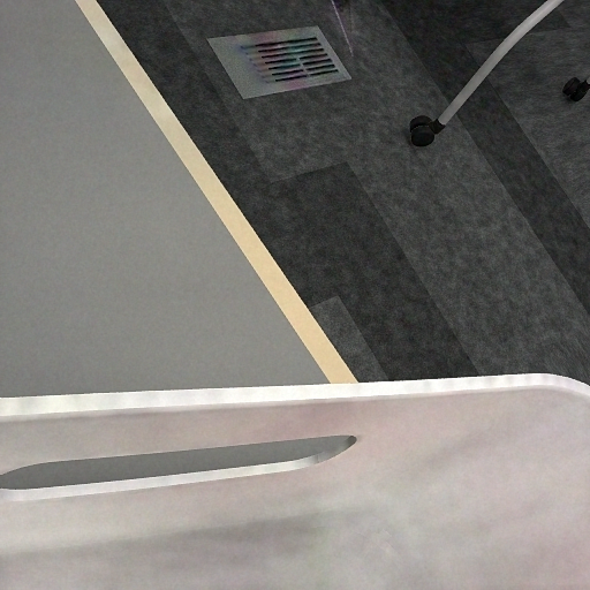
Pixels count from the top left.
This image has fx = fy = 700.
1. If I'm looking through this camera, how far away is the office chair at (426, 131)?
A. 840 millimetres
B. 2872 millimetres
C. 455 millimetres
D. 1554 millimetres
D.
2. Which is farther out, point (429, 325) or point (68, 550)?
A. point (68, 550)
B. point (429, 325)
B.
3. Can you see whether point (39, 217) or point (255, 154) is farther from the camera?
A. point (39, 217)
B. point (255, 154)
B.
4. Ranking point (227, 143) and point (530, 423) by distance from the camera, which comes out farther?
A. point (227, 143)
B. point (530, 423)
A.
